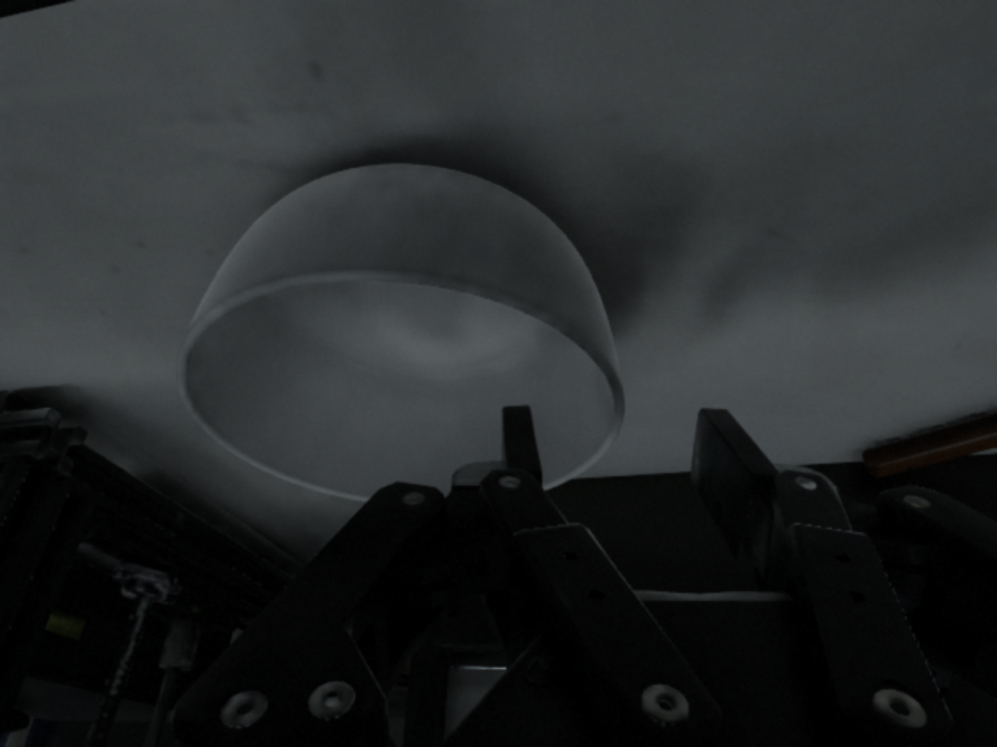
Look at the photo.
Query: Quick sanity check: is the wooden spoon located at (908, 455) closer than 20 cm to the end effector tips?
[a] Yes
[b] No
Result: a
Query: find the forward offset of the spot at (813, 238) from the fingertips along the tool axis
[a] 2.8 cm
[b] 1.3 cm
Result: a
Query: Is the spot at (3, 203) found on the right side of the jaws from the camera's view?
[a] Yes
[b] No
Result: b
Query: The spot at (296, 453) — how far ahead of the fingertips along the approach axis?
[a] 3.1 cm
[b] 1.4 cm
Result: a
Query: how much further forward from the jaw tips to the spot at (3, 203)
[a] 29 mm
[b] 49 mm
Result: a
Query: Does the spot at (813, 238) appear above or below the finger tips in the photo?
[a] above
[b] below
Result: a
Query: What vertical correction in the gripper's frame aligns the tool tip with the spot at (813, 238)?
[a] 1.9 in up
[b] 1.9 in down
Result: a
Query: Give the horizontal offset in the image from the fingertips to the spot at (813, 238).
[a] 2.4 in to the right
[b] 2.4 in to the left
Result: a
